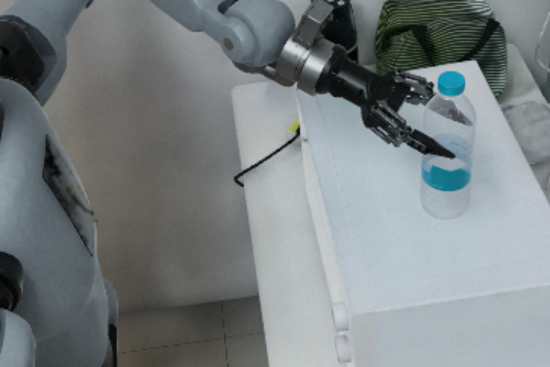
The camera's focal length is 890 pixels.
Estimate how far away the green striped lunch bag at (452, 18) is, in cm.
167.2
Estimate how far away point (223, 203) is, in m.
2.164
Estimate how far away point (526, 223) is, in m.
1.206
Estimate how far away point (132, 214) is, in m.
2.170
